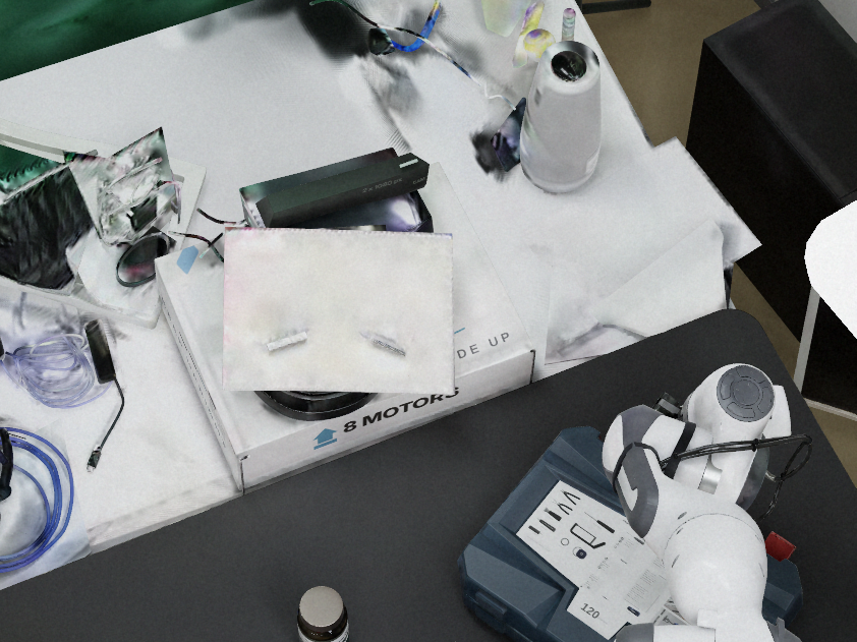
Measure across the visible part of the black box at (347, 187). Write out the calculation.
True size ≈ 22.9 cm
Endpoints: (248, 185), (417, 190)
Apparent size = √((417 - 248)² + (190 - 185)²) = 169 px
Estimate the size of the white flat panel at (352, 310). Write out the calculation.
True size ≈ 30.2 cm
Endpoints: (222, 308), (453, 312)
Apparent size = √((453 - 222)² + (312 - 308)²) = 231 px
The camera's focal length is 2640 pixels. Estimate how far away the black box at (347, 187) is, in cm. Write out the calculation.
Distance = focal length · true size / apparent size = 2640 · 22.9 / 169 = 357.7 cm
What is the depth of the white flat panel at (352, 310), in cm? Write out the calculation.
Distance = focal length · true size / apparent size = 2640 · 30.2 / 231 = 345.1 cm
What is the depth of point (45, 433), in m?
3.584
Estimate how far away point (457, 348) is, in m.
3.509
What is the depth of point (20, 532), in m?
3.505
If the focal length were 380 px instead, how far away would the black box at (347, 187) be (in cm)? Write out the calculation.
Distance = focal length · true size / apparent size = 380 · 22.9 / 169 = 51.5 cm
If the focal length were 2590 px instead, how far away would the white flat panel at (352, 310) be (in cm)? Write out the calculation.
Distance = focal length · true size / apparent size = 2590 · 30.2 / 231 = 338.6 cm
